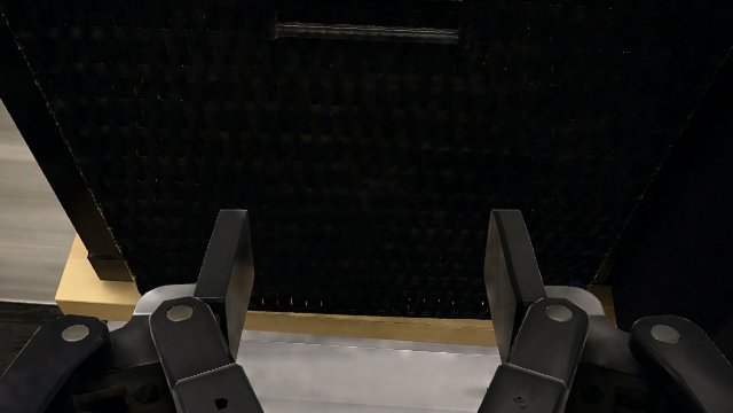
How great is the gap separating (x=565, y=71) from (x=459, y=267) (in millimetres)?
186

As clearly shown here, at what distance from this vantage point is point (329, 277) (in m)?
0.51

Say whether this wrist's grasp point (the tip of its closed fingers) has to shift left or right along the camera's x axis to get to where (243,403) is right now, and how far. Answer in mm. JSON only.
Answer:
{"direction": "left", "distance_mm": 20}

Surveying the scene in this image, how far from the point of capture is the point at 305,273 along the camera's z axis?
0.51 m

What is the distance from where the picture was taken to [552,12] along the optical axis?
1.027 feet

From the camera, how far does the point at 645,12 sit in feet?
1.02

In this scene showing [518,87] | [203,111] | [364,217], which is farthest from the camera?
[364,217]

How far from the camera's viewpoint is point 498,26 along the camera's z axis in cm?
32.3

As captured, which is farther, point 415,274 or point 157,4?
point 415,274

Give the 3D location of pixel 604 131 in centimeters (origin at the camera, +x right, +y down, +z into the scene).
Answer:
(11.6, -3.7, 37.4)

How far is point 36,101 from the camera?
1.417 ft

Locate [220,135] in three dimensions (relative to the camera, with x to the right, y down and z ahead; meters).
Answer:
(-0.074, -0.036, 0.391)

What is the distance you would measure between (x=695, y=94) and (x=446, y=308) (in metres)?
0.25

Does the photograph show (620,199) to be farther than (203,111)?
Yes

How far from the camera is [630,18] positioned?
0.32 metres

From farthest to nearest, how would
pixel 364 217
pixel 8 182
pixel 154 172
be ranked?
pixel 8 182 > pixel 364 217 > pixel 154 172

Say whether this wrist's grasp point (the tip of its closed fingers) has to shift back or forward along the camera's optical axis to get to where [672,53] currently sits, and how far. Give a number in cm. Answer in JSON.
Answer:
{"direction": "forward", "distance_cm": 13.5}

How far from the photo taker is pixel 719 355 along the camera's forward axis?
0.449 ft

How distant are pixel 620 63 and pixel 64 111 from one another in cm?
26.6

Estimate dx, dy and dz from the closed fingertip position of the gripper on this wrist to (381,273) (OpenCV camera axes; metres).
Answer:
(0.010, 0.038, 0.312)

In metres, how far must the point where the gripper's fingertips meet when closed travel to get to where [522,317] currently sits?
0.05

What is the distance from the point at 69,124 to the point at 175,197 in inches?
2.93

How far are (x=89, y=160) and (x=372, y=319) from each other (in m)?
0.27

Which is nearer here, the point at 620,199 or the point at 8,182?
the point at 620,199

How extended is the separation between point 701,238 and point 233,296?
1.071 ft

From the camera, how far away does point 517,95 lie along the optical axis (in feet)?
1.17

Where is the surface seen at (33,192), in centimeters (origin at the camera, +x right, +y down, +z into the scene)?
(-73.4, -3.2, 168.9)
